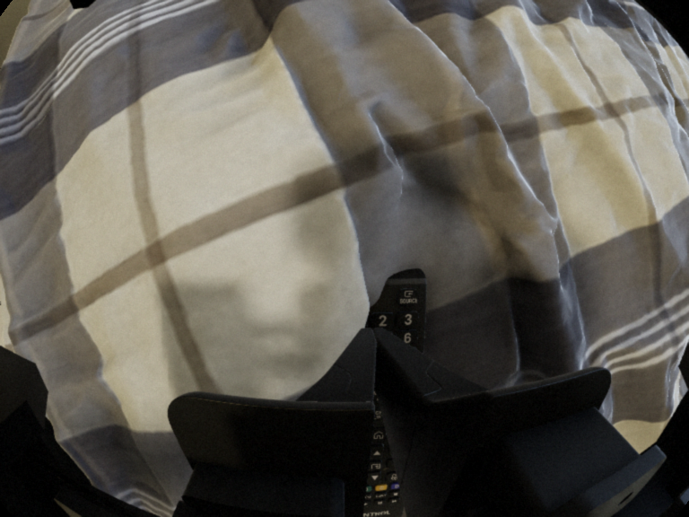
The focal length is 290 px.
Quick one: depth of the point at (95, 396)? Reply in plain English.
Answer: 115 millimetres from the camera.
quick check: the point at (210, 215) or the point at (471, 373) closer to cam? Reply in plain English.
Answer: That would be the point at (210, 215).
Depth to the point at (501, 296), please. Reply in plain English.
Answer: Approximately 129 millimetres.
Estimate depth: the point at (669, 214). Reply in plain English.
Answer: Looks like 109 millimetres.
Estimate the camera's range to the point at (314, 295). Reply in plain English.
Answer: 108 millimetres from the camera.
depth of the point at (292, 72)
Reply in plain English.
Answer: Maybe 102 millimetres.
